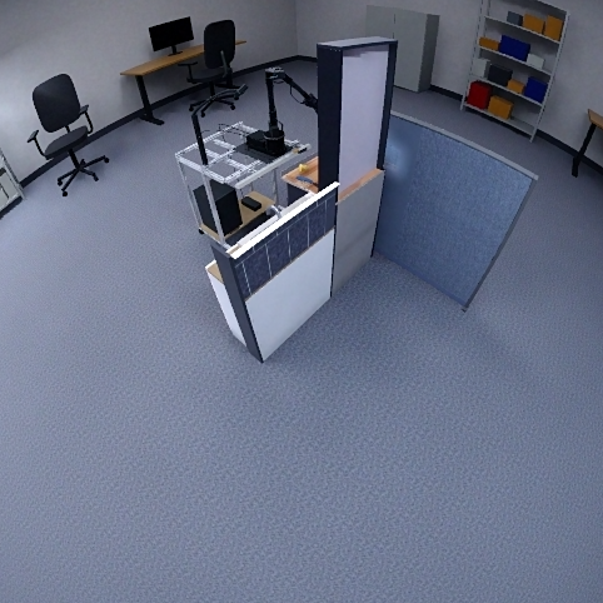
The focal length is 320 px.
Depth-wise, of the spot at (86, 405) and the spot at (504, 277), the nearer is the spot at (86, 405).
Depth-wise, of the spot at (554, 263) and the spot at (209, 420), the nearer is the spot at (209, 420).
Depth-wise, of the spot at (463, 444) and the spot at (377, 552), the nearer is the spot at (377, 552).
